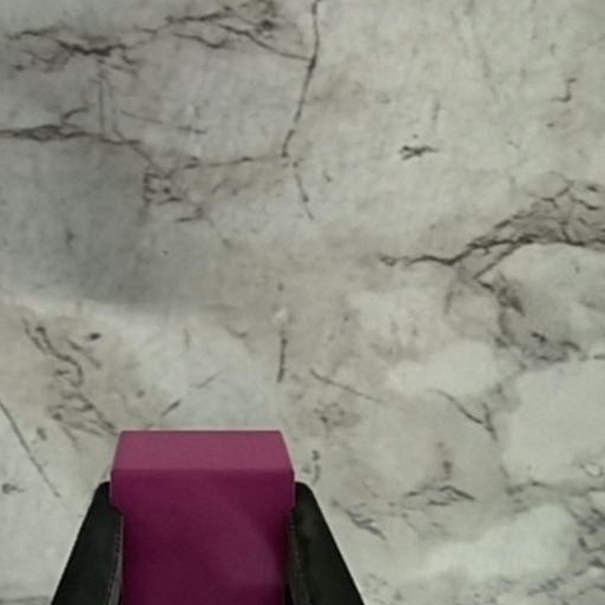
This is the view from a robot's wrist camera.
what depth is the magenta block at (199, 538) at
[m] Measured from the camera, the magenta block at (199, 538) is 0.107 m away.
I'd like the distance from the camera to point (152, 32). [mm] In camera coordinates, point (152, 32) has a depth of 136 mm.
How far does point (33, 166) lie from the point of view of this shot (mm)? From the viewpoint of this photo, point (33, 166) is 139 mm away.
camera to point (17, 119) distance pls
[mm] The camera is separated from point (17, 119) by 135 mm.
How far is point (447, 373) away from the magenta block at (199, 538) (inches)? Point (447, 373) and the magenta block at (199, 538) are 3.4 in apart.
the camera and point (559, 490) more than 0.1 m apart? yep
